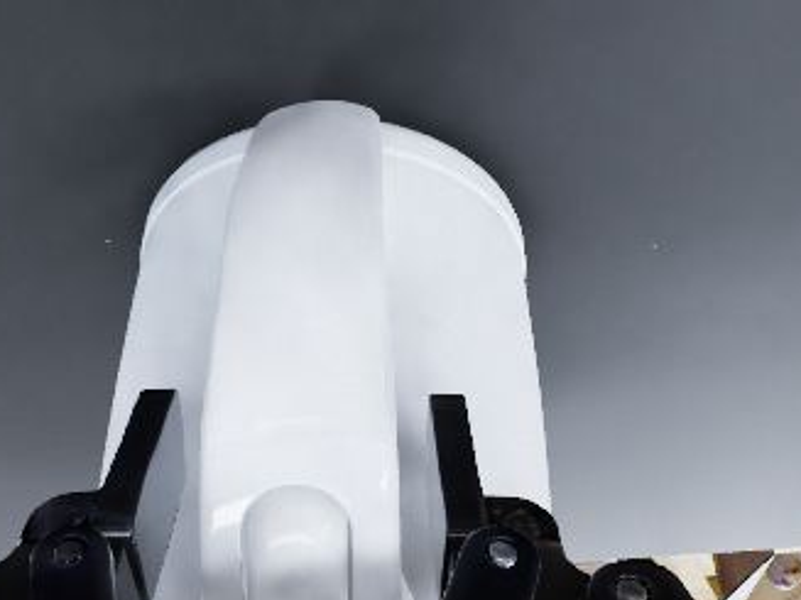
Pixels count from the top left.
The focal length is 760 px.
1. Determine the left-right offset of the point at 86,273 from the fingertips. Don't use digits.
nine centimetres to the left
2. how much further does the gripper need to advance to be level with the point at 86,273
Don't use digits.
thirteen centimetres
